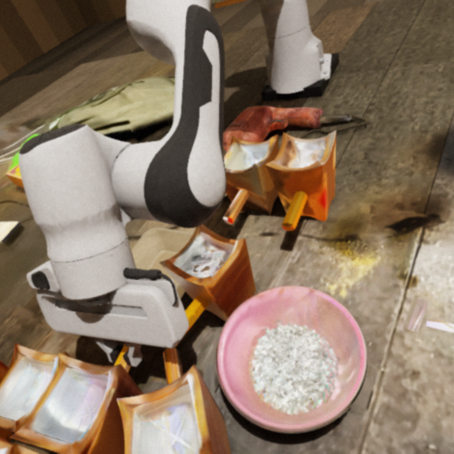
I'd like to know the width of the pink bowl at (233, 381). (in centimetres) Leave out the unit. 17.4
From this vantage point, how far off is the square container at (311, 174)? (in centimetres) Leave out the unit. 52.2
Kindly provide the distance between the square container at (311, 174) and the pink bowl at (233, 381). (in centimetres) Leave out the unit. 31.5
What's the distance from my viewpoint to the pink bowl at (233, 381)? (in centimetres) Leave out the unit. 41.8
